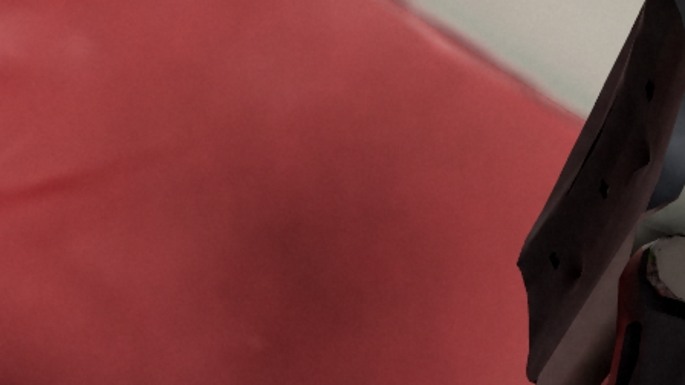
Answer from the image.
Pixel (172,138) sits 36.7 centimeters from the camera.
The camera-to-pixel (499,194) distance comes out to 36.7 centimeters.
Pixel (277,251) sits 35.4 centimeters from the camera.
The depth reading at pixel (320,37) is 38.5 centimeters.
